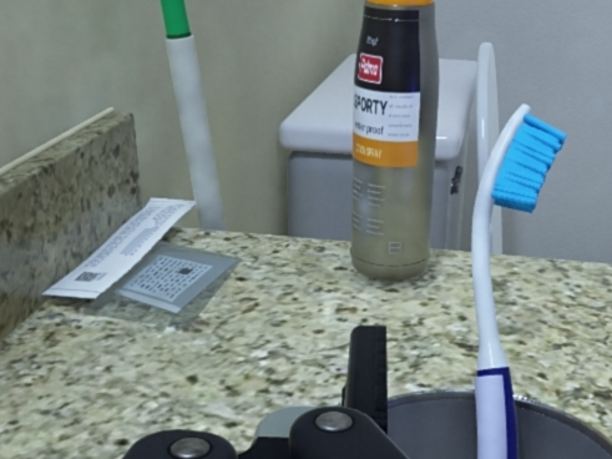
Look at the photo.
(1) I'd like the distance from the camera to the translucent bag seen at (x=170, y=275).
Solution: The depth is 22.5 in.
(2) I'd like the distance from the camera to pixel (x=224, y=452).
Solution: The depth is 4.4 in.
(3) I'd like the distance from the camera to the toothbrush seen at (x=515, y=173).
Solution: The depth is 9.7 in.
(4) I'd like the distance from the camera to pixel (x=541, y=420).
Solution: The depth is 9.5 in.
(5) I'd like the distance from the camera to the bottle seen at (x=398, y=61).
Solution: The depth is 20.8 in.
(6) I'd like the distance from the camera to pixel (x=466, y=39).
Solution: The depth is 67.1 in.
